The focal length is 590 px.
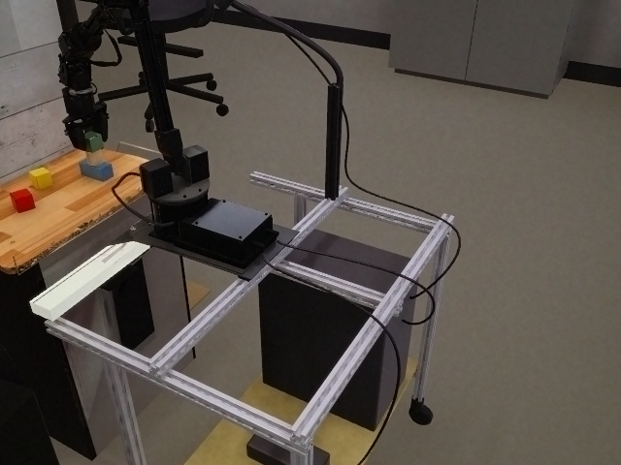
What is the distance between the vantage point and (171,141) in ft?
2.903

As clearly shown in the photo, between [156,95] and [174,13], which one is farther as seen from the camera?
[174,13]

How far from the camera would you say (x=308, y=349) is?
3.551 ft

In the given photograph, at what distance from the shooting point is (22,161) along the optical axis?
1167 millimetres

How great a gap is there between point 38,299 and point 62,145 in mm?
512

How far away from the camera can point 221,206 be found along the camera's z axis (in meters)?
0.945

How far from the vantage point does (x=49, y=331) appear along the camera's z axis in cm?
84.2

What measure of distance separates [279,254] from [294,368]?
0.938 ft

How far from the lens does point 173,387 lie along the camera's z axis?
0.746 m

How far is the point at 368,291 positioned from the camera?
0.905m

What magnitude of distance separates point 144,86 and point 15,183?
181.9cm

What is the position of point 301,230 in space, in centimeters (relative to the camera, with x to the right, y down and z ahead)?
(-1.6, -0.4, 100.9)

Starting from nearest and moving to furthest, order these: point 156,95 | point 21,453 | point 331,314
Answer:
point 21,453 → point 156,95 → point 331,314

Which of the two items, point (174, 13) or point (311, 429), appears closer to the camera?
point (311, 429)

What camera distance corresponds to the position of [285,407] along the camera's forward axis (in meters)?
1.157

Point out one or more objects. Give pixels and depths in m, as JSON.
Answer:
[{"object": "yellow block", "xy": [43, 182], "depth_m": 1.122}, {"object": "red block", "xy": [24, 196], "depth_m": 1.046}, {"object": "green block", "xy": [93, 146], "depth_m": 1.125}, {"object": "blue block", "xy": [100, 175], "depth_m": 1.148}]

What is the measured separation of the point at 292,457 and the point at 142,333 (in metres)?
0.663

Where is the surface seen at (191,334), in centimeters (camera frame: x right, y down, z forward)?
(-15.9, 13.7, 79.0)
